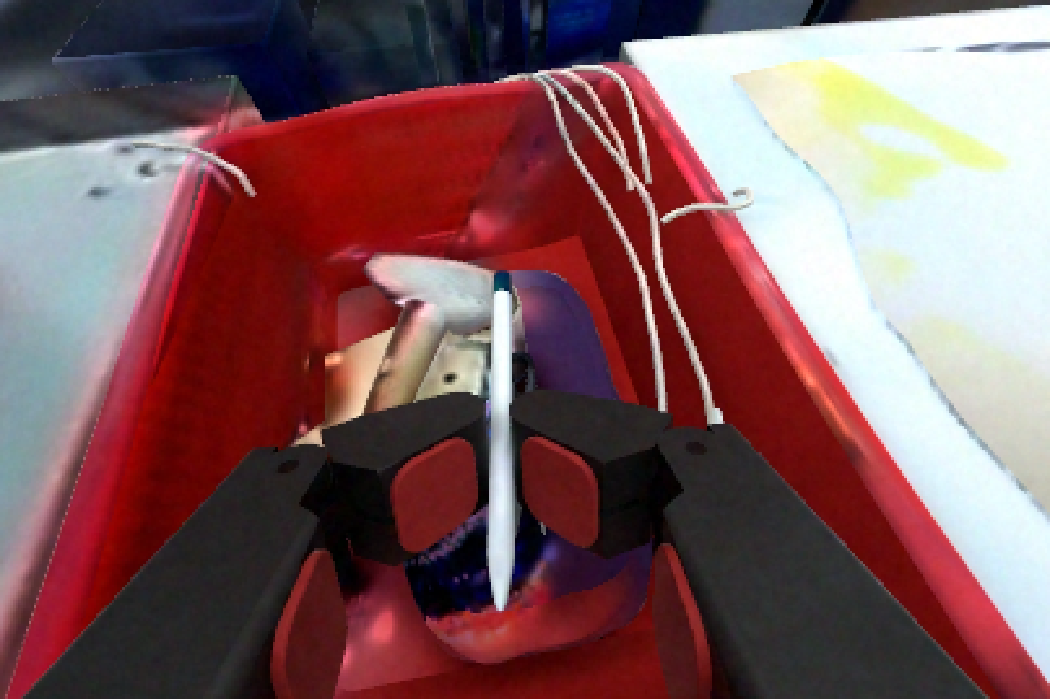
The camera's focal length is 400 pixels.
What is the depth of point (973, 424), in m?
0.16
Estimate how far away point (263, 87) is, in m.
1.04
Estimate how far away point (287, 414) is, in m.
0.25
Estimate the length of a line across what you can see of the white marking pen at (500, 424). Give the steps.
Actual size ≈ 13.7 cm
Edge pixels: (500, 270), (500, 610)
Size in pixels = 610 - 270 = 340 px
